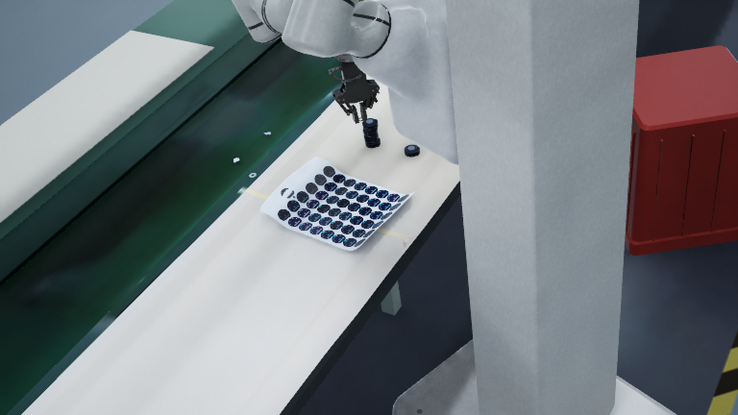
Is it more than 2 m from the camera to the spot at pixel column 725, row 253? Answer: yes
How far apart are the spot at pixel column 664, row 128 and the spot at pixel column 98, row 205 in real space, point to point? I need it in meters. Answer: Around 1.38 m.
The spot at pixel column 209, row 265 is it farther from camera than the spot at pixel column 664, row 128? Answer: no
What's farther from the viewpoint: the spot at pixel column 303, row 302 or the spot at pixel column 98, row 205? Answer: It's the spot at pixel column 98, row 205.
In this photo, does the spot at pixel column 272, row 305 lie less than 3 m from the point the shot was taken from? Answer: yes
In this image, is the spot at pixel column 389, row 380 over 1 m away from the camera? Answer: yes
